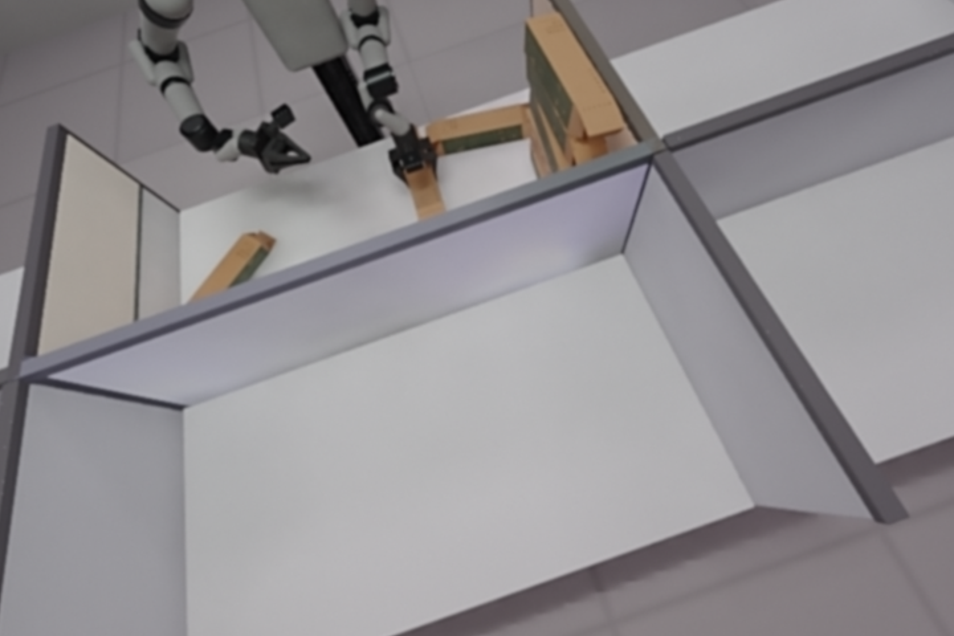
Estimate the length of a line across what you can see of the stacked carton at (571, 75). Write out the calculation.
Actual size ≈ 8.9 cm
Edge pixels: (544, 90), (592, 65)
Size in pixels = √((592 - 544)² + (90 - 65)²) = 54 px
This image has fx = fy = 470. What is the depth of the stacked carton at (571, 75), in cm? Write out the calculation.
Depth = focal length · actual size / size in pixels = 470 · 8.9 / 54 = 77.5 cm
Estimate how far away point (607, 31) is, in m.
2.302
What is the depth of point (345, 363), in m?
0.992
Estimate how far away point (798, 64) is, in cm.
115.1
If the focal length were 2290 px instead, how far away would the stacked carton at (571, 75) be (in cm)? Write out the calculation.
Depth = focal length · actual size / size in pixels = 2290 · 8.9 / 54 = 377.4 cm
